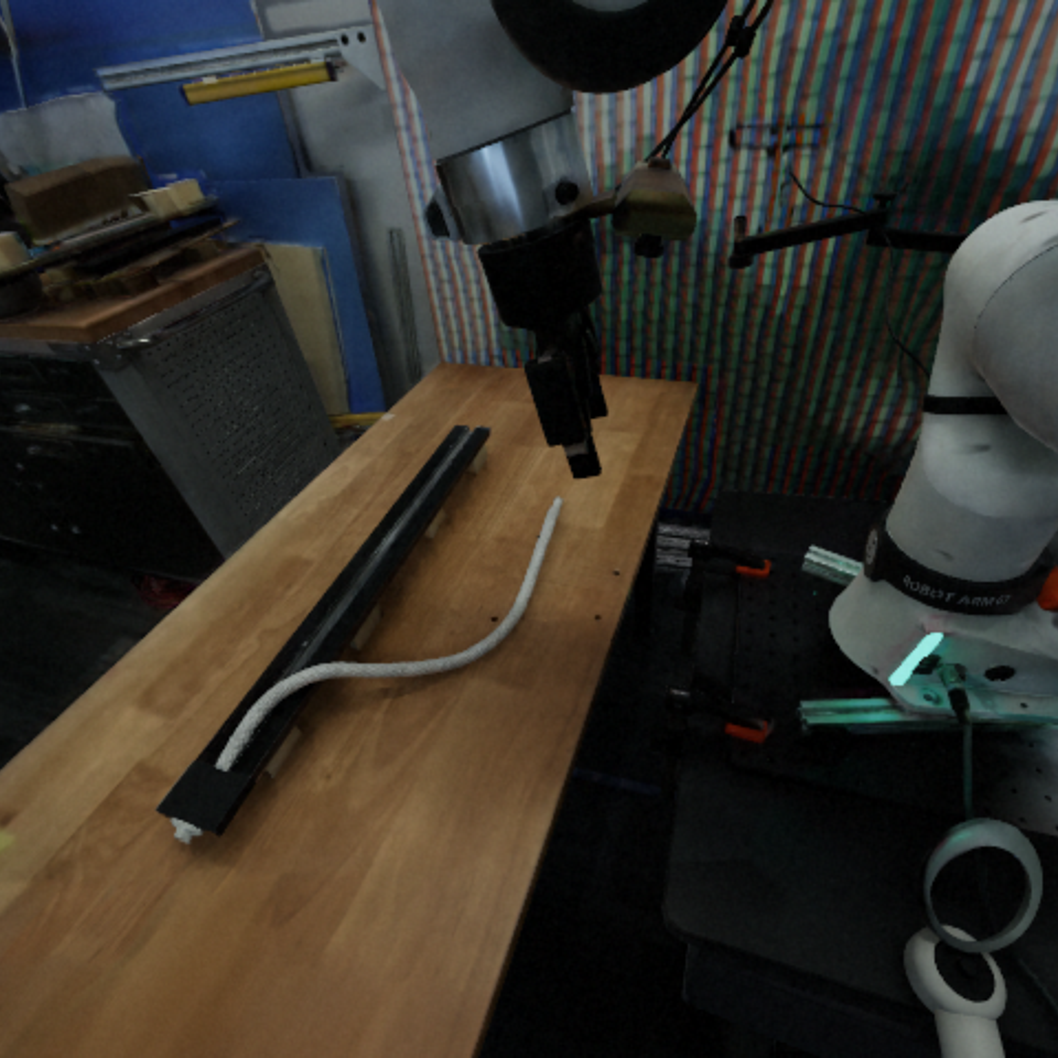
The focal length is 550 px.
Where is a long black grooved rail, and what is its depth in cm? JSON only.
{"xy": [450, 461], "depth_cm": 90.0}
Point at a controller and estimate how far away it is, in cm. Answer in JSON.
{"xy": [951, 966], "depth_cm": 38.4}
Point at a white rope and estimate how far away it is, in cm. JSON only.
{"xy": [285, 688], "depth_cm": 56.7}
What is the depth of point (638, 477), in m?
0.90
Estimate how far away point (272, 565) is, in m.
0.82
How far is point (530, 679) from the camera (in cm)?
63.4
